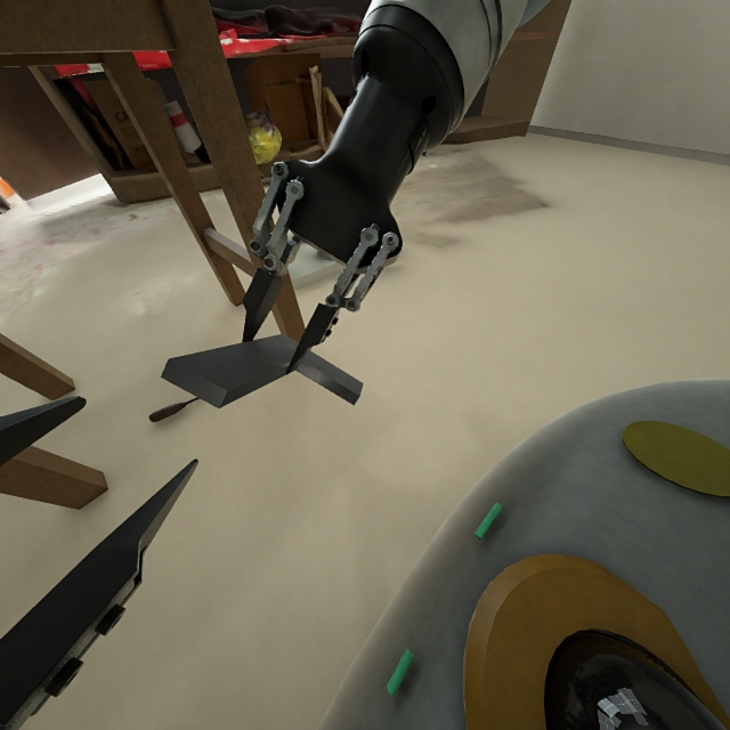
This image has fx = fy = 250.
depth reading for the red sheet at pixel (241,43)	93.8 centimeters.
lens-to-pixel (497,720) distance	6.6 centimeters.
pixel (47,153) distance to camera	106.7 centimeters.
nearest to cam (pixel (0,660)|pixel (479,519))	Pixel (0,660).
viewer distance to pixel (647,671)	6.2 centimeters.
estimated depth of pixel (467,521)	13.7 centimeters.
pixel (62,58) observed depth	30.0 centimeters.
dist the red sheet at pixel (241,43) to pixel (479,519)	160.1 centimeters.
